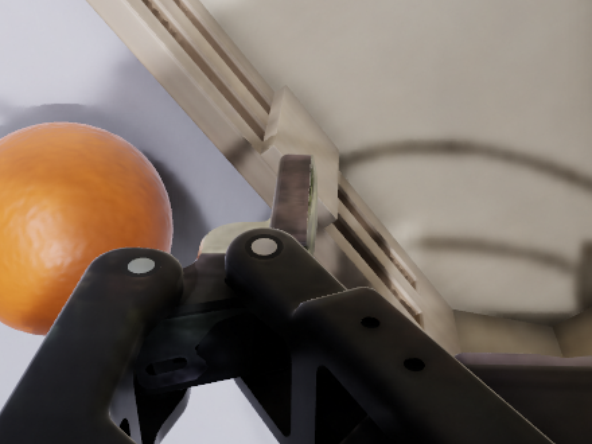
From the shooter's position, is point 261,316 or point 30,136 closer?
point 261,316

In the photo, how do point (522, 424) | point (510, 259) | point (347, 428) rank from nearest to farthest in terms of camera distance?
1. point (522, 424)
2. point (347, 428)
3. point (510, 259)

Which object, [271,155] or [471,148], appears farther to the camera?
[471,148]

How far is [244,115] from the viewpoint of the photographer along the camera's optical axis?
23.2 centimetres

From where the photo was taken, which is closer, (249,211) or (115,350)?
(115,350)

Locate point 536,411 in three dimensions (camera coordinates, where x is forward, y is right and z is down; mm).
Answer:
(91, 29, 23)

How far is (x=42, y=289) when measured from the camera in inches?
8.85

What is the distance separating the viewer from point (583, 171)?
0.878 ft

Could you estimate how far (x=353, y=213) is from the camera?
270 millimetres

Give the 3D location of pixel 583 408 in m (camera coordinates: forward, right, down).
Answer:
(0.091, 0.035, 0.022)

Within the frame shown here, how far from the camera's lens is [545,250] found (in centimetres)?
28.5

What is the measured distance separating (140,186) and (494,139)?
12.1 centimetres

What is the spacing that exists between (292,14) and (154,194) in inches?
2.88

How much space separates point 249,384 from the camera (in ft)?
0.410

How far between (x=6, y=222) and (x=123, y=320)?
0.134 m

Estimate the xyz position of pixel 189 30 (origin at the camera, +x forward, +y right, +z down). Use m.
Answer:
(0.223, -0.031, -0.056)

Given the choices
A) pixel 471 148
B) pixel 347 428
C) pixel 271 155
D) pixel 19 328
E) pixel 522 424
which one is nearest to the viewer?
pixel 522 424

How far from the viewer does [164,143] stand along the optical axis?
276mm

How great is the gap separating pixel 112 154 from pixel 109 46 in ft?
0.143

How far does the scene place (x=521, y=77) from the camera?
0.825 ft

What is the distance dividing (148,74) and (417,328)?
0.192 metres

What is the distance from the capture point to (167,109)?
269mm

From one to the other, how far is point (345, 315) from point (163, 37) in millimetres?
131
